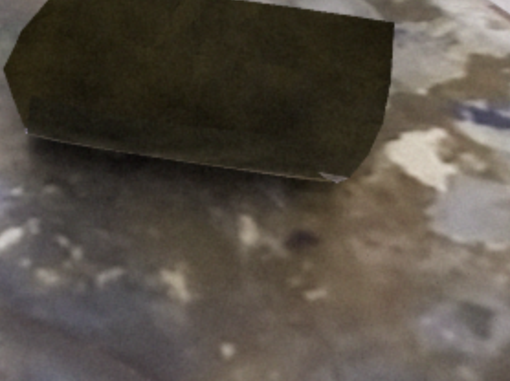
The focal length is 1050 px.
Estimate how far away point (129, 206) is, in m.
0.218
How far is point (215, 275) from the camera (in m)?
0.204
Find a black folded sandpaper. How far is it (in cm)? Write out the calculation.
Pixel: (136, 94)
Endpoints: (11, 52), (386, 105)
Size in the image = sqrt((386 - 11)**2 + (105 - 52)**2) = 379 px
Actual size ~ 8.7 cm
Distance from the camera = focal length * actual size / size in the image = 1050 * 8.7 / 379 = 24.1 cm
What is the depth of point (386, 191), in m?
0.222
